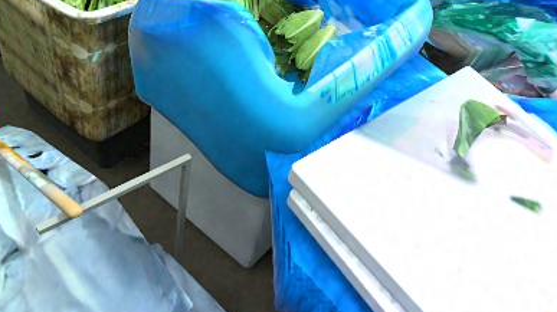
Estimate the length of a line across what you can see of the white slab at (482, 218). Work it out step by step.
Real span ≈ 41.7 cm
Endpoints: (385, 112), (539, 280)
Apparent span = √((539 - 385)² + (280 - 112)²) = 228 px
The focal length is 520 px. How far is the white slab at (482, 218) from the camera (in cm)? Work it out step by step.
Distance = focal length × real span / apparent span = 520 × 41.7 / 228 = 95.1 cm
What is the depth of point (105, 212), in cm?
111.4
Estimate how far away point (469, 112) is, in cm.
101.7
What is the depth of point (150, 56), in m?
1.121
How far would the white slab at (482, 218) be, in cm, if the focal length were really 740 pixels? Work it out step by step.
Distance = focal length × real span / apparent span = 740 × 41.7 / 228 = 135.3 cm
